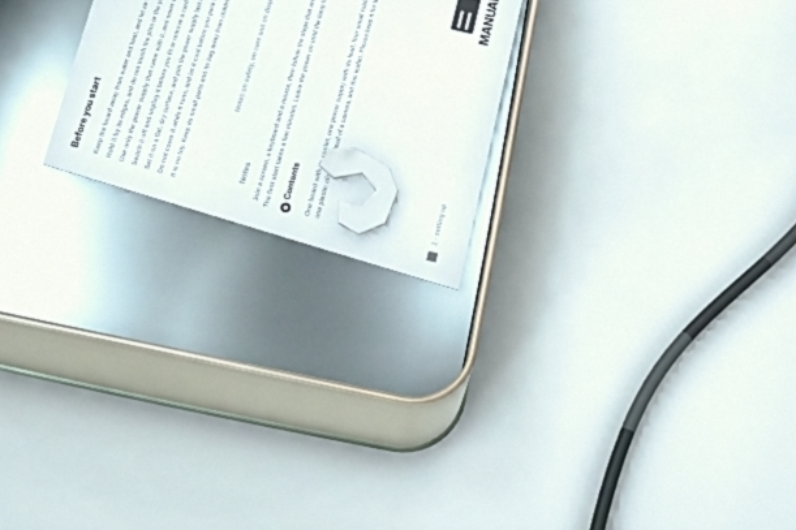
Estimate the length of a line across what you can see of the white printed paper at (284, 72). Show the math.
Physical span ~ 13.6 cm
Edge pixels: (88, 14), (492, 135)
Span in the image = sqrt((492 - 88)**2 + (135 - 14)**2) = 422 px
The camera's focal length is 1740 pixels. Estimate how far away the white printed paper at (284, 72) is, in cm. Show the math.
Depth = focal length * physical span / span in the image = 1740 * 13.6 / 422 = 56.1 cm
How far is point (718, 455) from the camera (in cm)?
52.2
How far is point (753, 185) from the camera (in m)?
0.558
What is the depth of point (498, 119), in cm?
55.7
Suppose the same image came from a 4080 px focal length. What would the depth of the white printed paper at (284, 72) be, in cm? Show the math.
Depth = focal length * physical span / span in the image = 4080 * 13.6 / 422 = 131.5 cm
